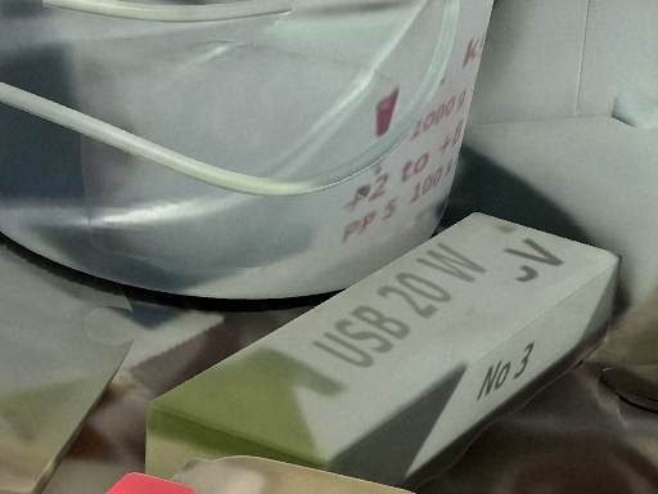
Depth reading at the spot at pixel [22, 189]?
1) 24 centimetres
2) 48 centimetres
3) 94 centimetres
2
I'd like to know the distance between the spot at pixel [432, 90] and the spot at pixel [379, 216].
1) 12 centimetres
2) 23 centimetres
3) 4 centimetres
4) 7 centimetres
4
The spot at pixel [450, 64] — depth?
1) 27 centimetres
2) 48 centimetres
2
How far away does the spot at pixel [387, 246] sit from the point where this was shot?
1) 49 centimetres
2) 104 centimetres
1
